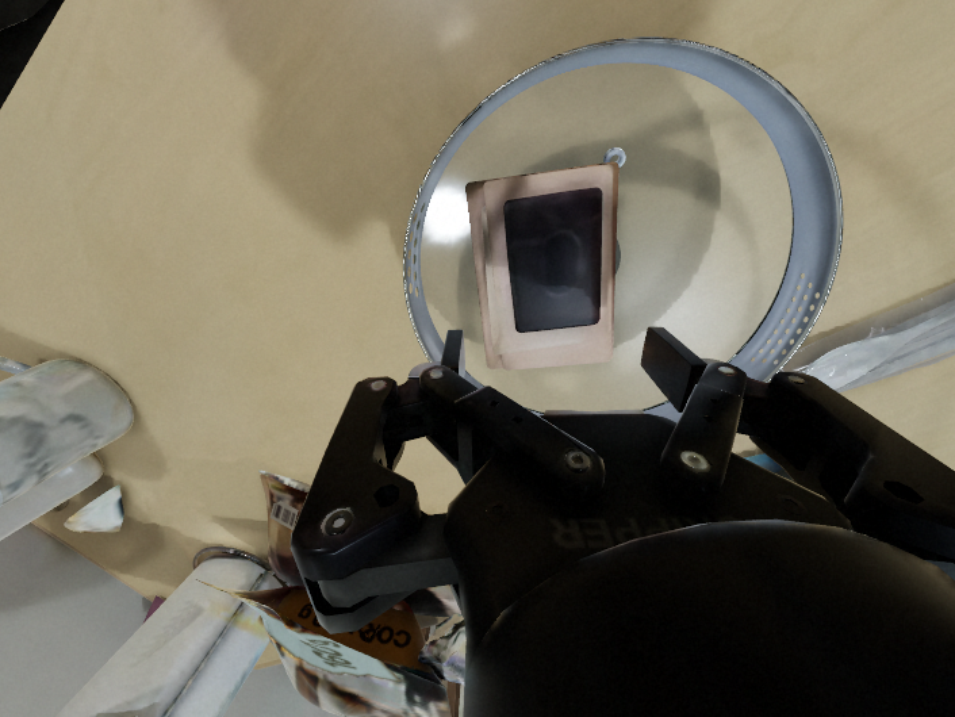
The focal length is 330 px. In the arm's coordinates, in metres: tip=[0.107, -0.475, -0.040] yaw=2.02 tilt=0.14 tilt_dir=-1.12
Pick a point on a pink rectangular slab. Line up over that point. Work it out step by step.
Pink rectangular slab: pixel (559, 309)
Going straight down, the gripper lands at: (546, 317)
Offset right in the image ≈ 0.007 m
Offset up in the image ≈ 0.005 m
Image right, in the arm's axes = (cos(yaw), sin(yaw)) = (cos(2.02), sin(2.02)) = (-0.434, 0.901)
Image up, in the arm's axes = (-sin(yaw), cos(yaw)) = (-0.901, -0.434)
Move = offset right × image right + offset up × image up = 0.007 × (-0.434, 0.901) + 0.005 × (-0.901, -0.434) = (-0.008, 0.004) m
New position = tip + move = (0.107, -0.475) + (-0.008, 0.004) = (0.099, -0.471) m
Length of the move = √((-0.008)² + 0.004²) = 0.009 m
Lined up already (within 0.02 m)? 0.009 < 0.02, so yes
